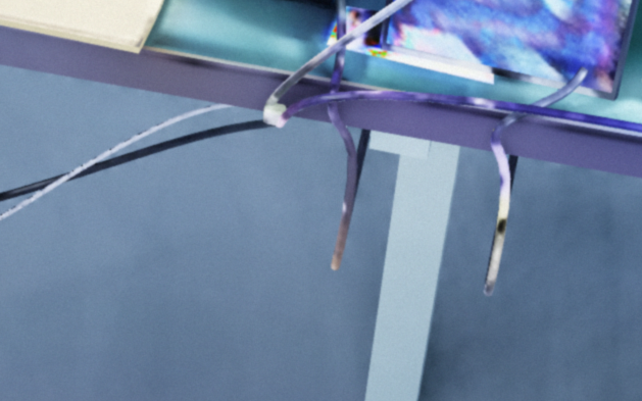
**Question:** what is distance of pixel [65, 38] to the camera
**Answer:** roughly 1.10 m

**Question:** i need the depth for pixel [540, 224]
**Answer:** roughly 1.99 m

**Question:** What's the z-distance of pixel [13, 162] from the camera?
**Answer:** roughly 1.99 m

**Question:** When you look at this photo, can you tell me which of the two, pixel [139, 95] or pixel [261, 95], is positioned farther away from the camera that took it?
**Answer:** pixel [139, 95]

